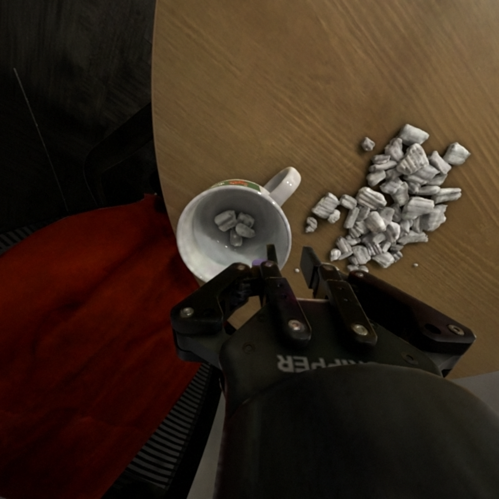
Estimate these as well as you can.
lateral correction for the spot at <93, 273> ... Left.
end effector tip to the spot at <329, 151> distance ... 0.154 m.
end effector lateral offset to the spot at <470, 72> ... Right 0.194 m.
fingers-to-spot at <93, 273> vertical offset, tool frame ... Down 0.049 m.
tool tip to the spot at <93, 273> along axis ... 0.036 m.
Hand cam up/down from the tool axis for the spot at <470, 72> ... Up.
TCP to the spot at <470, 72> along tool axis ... 0.111 m.
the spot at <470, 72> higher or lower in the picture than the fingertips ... Higher.
